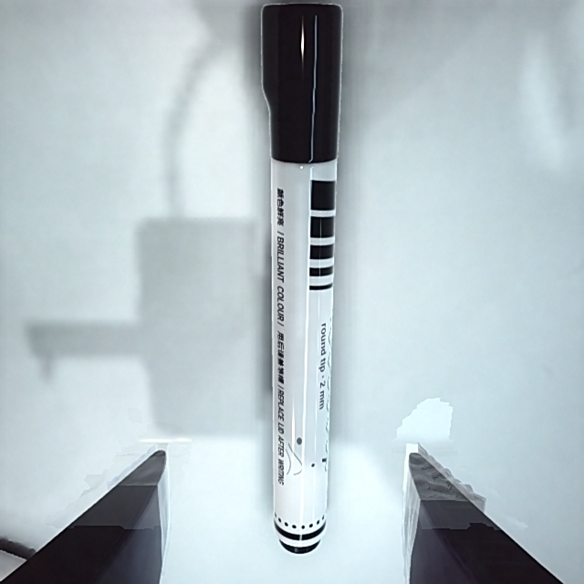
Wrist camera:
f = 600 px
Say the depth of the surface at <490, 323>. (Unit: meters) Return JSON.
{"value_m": 0.158}

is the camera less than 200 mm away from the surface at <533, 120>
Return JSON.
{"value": true}

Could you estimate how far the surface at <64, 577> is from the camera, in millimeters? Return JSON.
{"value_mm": 68}

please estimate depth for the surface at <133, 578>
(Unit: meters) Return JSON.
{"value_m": 0.079}

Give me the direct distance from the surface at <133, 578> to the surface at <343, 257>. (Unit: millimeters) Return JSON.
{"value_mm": 92}

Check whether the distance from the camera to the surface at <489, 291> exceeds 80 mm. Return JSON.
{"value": true}

